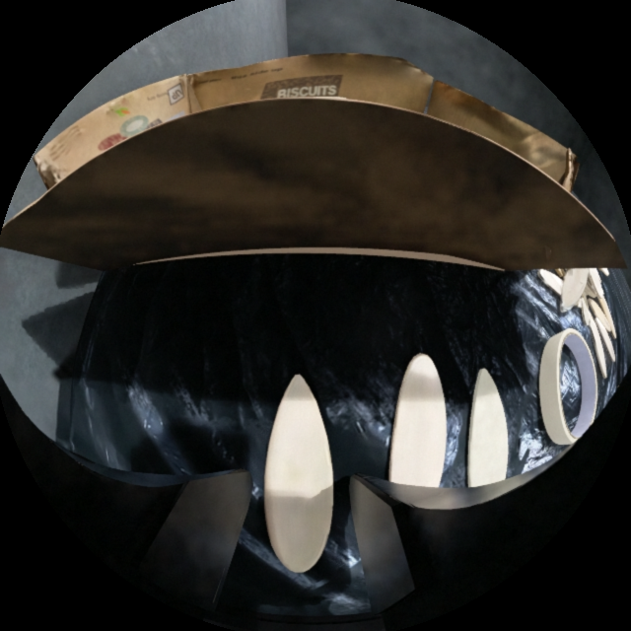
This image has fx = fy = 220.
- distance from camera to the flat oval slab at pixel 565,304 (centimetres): 11.6
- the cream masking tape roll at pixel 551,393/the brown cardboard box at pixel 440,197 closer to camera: brown cardboard box
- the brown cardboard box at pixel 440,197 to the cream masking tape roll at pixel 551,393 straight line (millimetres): 149
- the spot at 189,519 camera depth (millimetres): 32
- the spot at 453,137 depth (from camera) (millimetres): 29
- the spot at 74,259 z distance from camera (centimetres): 8.5
